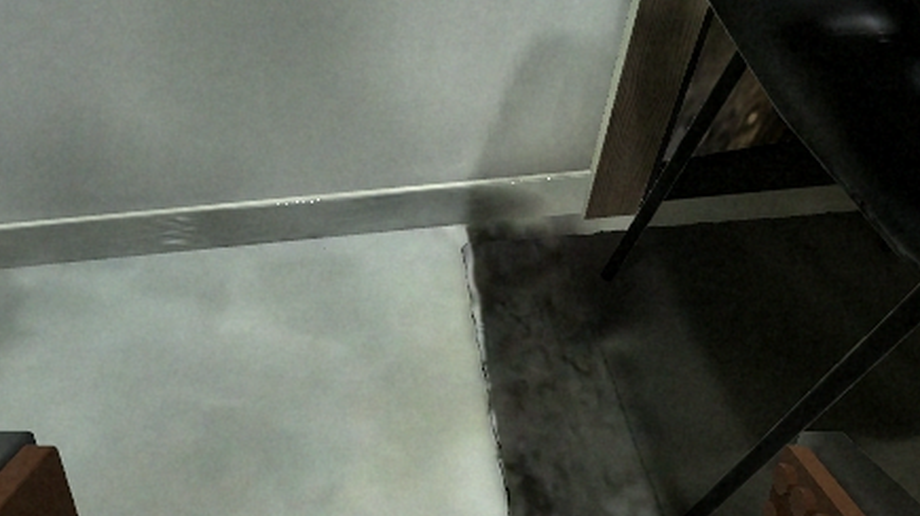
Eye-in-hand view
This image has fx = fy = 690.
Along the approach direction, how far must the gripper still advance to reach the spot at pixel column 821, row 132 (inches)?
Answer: Approximately 12.5 inches.
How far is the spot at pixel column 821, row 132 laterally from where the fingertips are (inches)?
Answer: 8.4 inches to the right.
